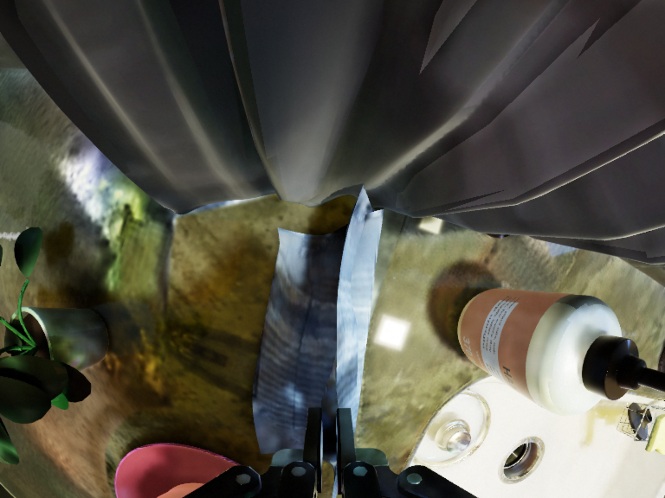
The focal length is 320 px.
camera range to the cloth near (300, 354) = 9 inches
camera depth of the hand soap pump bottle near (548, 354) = 5 inches
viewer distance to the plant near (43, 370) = 4 inches
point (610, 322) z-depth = 4 inches
